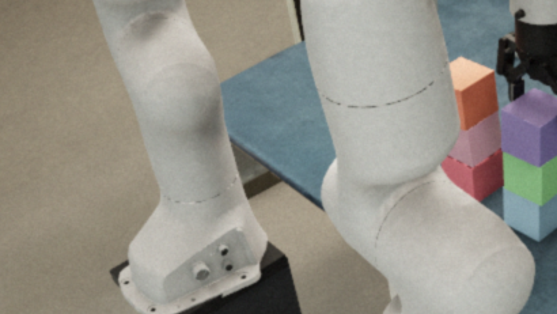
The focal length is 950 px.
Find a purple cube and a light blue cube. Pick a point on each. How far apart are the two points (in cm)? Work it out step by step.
Purple cube: pixel (526, 127), depth ≈ 127.3 cm
Light blue cube: pixel (556, 215), depth ≈ 139.4 cm
Gap across the image ≈ 13.1 cm
Depth gap = 139.4 - 127.3 = 12.1 cm
Total distance = √(gap across the image² + depth gap²) = √(13.1² + 12.1²) = 17.8 cm
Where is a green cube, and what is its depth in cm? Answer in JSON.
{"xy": [554, 180], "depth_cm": 133.9}
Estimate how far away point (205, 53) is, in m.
1.146
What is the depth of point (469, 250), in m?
0.806
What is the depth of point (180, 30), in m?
1.156
